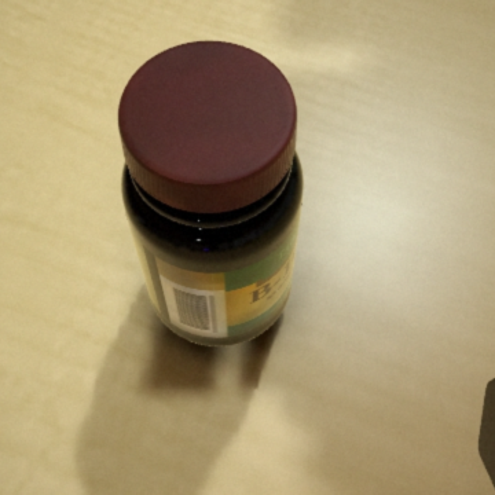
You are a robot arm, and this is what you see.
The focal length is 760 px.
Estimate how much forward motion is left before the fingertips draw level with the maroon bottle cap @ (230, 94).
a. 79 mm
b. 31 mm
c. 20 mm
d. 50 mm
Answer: a. 79 mm
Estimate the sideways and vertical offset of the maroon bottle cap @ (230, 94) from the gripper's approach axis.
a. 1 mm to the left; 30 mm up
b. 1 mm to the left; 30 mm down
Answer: a. 1 mm to the left; 30 mm up
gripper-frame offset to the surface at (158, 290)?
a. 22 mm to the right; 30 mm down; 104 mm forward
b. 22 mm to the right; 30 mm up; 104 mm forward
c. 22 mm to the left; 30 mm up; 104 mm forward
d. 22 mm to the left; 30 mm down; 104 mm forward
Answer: d. 22 mm to the left; 30 mm down; 104 mm forward
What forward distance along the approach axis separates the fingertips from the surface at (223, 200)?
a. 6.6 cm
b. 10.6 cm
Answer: a. 6.6 cm
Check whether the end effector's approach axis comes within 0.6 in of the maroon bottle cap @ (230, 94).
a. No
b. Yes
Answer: a. No
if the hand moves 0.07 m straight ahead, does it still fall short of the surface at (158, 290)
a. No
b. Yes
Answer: b. Yes
